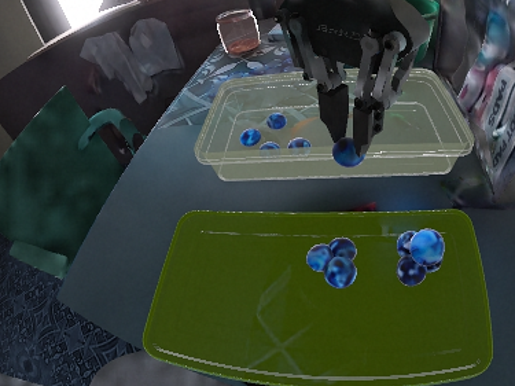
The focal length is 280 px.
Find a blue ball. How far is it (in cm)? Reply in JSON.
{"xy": [345, 153], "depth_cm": 20.4}
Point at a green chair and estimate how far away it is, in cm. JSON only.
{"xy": [44, 175], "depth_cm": 71.0}
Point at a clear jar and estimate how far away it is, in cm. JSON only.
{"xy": [232, 36], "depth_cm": 54.5}
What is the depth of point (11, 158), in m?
0.585
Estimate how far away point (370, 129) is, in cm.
17.0
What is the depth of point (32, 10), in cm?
101.5
